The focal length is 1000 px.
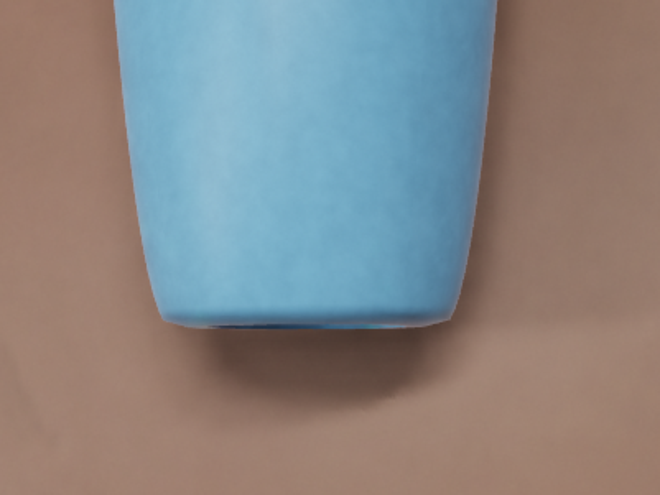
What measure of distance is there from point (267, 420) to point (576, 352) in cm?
6.6

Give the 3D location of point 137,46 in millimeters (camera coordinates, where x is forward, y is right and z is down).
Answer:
(170, -33, -34)

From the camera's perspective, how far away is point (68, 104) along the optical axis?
235mm

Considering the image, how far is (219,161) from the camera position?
6.26 inches

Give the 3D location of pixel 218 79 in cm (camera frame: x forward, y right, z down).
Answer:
(15.8, -1.8, -2.6)

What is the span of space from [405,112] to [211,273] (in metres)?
0.040

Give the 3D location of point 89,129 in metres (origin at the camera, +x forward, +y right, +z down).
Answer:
(0.233, -0.056, -0.028)

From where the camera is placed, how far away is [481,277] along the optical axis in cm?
21.2

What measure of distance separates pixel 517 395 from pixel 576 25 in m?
0.081

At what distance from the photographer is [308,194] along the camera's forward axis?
0.513 ft

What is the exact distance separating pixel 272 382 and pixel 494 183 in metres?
0.064

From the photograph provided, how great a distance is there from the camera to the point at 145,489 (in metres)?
0.214

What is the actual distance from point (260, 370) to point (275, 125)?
0.245 ft

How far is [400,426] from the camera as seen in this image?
0.683 ft

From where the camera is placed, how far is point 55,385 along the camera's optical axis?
222mm

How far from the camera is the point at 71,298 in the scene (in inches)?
8.87

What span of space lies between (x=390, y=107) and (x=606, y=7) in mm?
84

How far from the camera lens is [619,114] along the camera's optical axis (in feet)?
0.704
